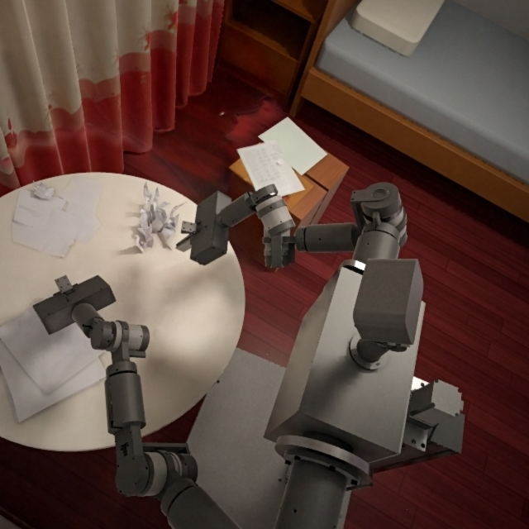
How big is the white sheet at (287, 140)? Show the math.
Physical size ≈ 26.9 cm
Edge pixels: (272, 126), (314, 165)
Size in pixels = √((314 - 272)² + (165 - 126)²) = 57 px
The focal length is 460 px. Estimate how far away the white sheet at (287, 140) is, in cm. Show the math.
Distance = focal length × physical size / size in pixels = 460 × 26.9 / 57 = 217.1 cm
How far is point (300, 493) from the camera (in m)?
0.707
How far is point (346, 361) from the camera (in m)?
0.767
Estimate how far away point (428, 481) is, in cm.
193.8
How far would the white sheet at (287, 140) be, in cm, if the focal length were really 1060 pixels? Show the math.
Distance = focal length × physical size / size in pixels = 1060 × 26.9 / 57 = 500.2 cm
